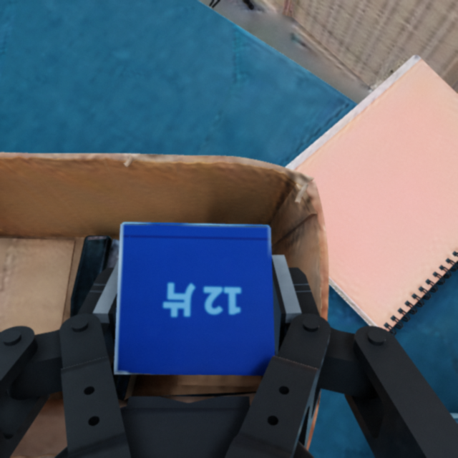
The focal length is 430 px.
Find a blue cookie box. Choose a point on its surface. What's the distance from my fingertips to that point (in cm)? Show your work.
Where the fingertips would meet: pixel (203, 278), depth ~ 17.3 cm
Blue cookie box: pixel (163, 293), depth ~ 12.4 cm
Ahead = object depth - fingertip depth = 12.4 - 17.3 = -4.9 cm
Right of the fingertips ~ -0.9 cm
Down from the fingertips ~ -0.1 cm
Straight-line distance = sqrt(ahead**2 + right**2 + down**2) = sqrt((-4.9)**2 + (-0.9)**2 + (-0.1)**2) = 5.0 cm
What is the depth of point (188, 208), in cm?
27.4
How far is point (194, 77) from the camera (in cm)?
39.0
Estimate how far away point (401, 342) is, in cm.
33.3
